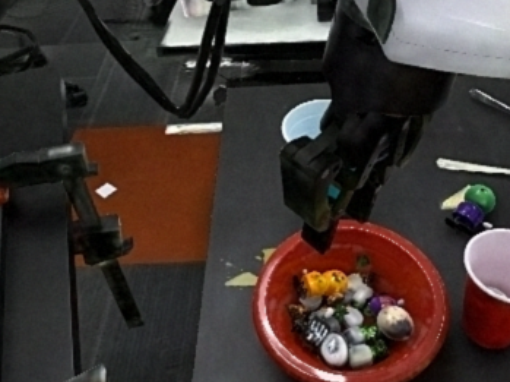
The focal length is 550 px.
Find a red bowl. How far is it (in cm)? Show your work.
Position in the image: (424, 306)
Opposite edges: (264, 265), (438, 352)
Span in pixels = √((438 − 264)² + (352 − 265)²) = 195 px
Real span ≈ 17.5 cm
Distance from the camera = focal length × real span ÷ span in pixels = 550 × 17.5 ÷ 195 = 49.4 cm
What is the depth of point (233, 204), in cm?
66.8
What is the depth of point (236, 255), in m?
0.61
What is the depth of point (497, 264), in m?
0.51
